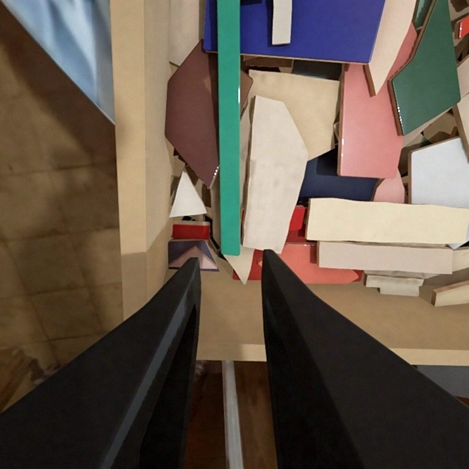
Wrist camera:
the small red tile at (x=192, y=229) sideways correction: Left 2 centimeters
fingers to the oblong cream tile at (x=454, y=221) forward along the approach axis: 6 centimeters
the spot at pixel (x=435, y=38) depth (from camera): 13 centimeters
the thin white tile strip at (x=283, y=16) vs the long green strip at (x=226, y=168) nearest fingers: The long green strip
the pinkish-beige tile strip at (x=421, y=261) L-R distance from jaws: Right 10 centimeters
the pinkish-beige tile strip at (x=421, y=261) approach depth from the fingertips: 5 centimeters
